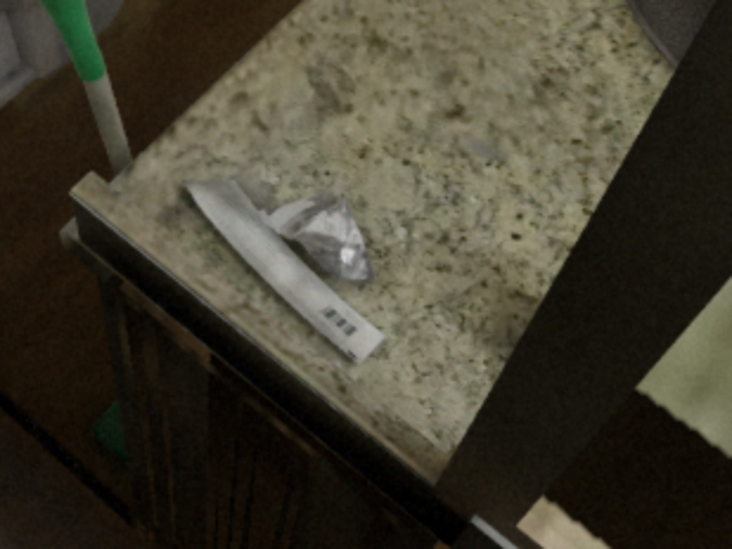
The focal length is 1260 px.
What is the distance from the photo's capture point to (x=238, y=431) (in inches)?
38.62

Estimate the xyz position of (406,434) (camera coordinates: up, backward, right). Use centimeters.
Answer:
(-9.6, -79.2, 2.3)

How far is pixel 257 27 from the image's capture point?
6.578 feet

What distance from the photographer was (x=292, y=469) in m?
0.96

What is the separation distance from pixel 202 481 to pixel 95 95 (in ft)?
1.55

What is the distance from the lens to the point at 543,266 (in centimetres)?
94.0

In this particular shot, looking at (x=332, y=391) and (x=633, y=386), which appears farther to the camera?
(x=332, y=391)

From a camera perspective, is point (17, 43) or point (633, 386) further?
point (17, 43)

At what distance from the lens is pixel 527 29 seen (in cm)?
103.0

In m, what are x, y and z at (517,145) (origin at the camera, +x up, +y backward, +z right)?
(0.100, -0.982, 0.115)

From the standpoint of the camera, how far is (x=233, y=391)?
93.1 cm

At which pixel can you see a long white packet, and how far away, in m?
(337, 313), 0.898 m

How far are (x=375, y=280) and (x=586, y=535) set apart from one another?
27.6cm

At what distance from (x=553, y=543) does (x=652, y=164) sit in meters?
0.36

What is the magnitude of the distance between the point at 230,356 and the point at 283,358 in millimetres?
71

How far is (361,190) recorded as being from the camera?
3.115ft

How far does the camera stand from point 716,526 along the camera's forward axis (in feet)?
1.96
